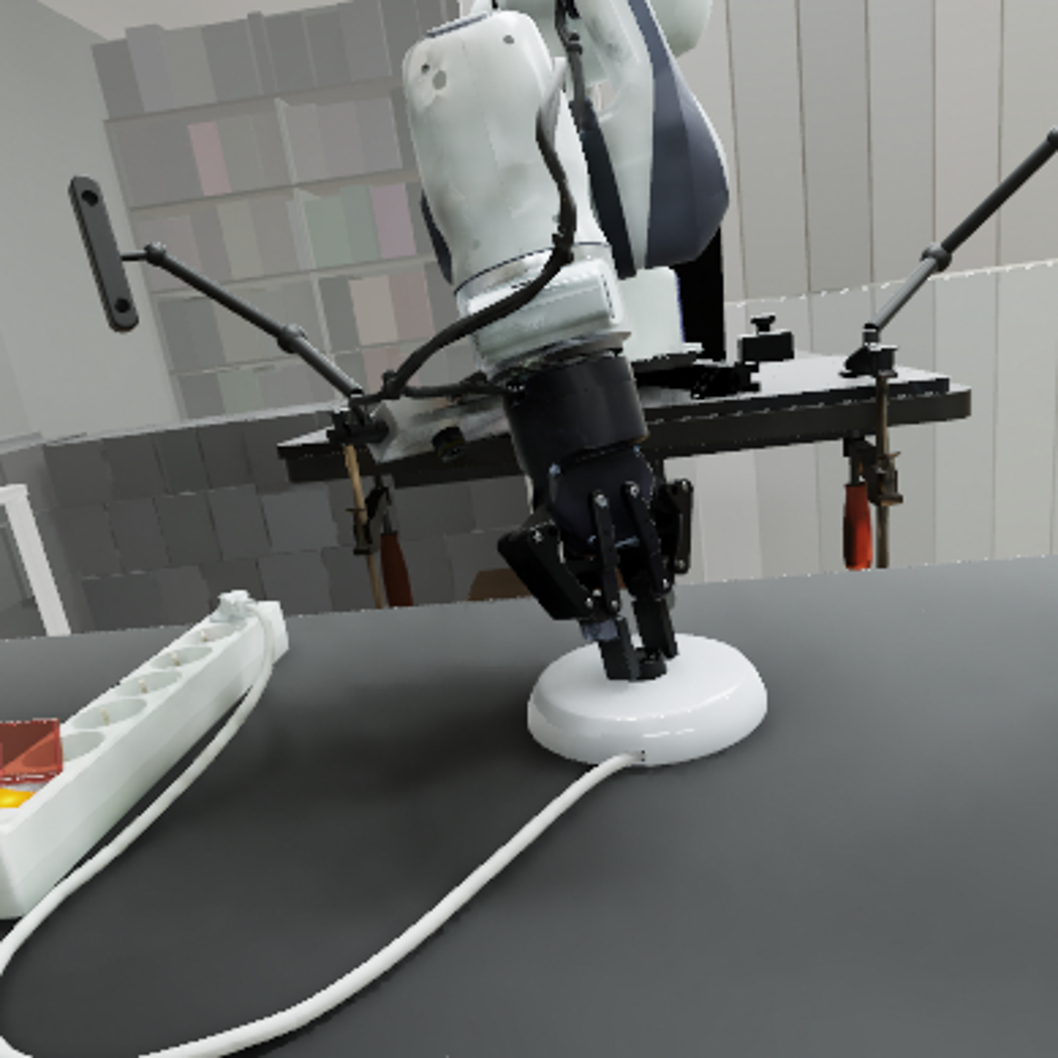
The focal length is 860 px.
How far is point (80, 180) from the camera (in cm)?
97.8
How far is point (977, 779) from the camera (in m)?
0.394
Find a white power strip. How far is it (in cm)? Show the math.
Location: (131, 749)
Edges: (12, 720), (115, 823)
Size in the image = sqrt((115 - 12)**2 + (823 - 720)**2) = 146 px
Physical size ~ 7.2 cm
Distance from the camera = focal length * physical size / size in the image = 860 * 7.2 / 146 = 42.4 cm
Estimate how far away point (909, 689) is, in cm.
48.8
